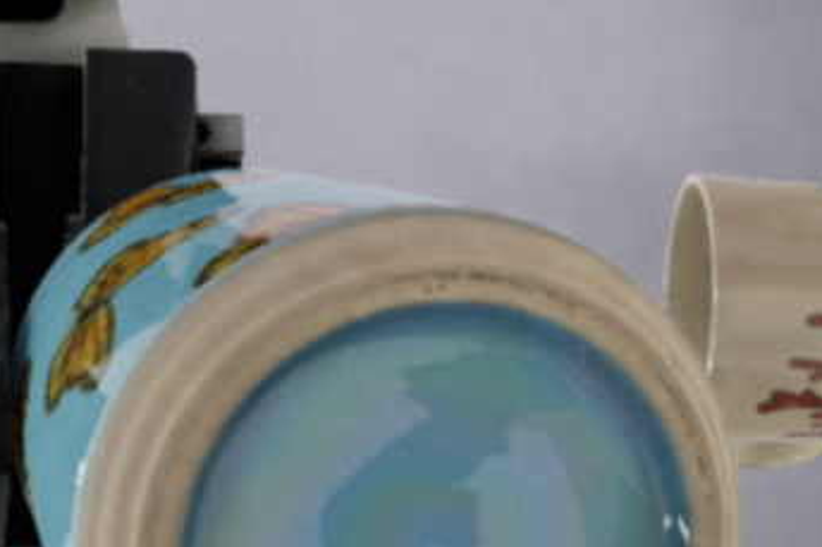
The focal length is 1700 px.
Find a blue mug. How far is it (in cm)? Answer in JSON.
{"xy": [304, 397], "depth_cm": 19.8}
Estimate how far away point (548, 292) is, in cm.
20.2
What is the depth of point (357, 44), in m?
0.720
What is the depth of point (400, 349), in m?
0.201
